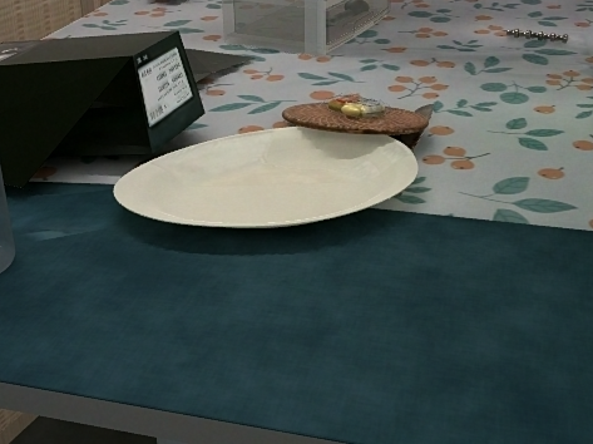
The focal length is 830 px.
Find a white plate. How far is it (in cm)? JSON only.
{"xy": [297, 176], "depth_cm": 73.9}
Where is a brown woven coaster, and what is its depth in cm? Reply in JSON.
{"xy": [379, 127], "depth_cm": 75.9}
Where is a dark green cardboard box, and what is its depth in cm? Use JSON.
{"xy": [43, 100], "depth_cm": 74.2}
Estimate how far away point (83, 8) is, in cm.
137.2
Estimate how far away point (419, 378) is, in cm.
49.1
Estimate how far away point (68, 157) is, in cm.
79.2
